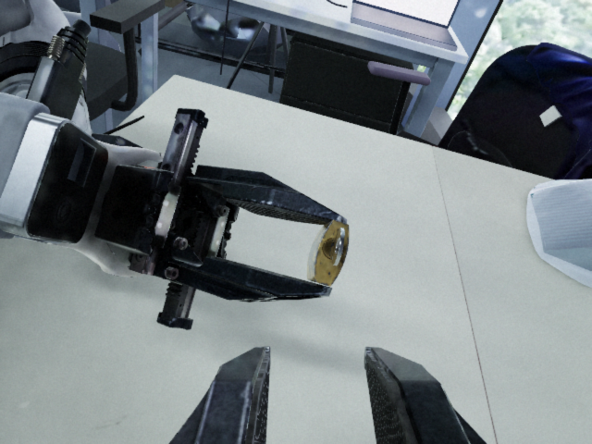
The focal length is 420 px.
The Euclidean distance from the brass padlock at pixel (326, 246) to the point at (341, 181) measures 35.0cm.
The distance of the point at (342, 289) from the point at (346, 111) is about 122.6cm.
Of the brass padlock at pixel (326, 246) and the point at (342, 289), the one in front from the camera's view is the brass padlock at pixel (326, 246).
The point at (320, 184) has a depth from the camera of 48.5cm.
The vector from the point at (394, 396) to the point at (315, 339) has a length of 26.1cm.
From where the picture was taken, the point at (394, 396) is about 7.0cm away.
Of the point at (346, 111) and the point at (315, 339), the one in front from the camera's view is the point at (315, 339).
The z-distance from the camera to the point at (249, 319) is 32.4cm.
